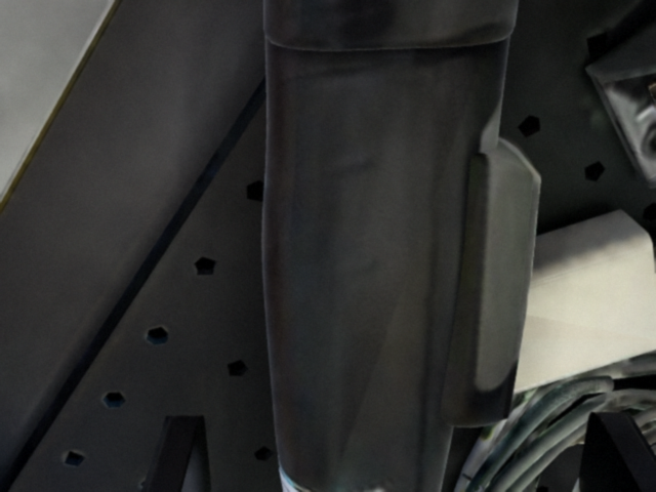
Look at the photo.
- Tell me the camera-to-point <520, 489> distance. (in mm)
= 237
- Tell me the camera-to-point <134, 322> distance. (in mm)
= 204
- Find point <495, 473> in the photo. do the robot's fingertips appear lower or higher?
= higher
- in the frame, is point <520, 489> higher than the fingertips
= no
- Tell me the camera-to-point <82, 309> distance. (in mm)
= 213
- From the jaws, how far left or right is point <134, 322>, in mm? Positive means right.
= -66
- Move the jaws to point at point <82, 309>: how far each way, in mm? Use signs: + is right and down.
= -83, -3
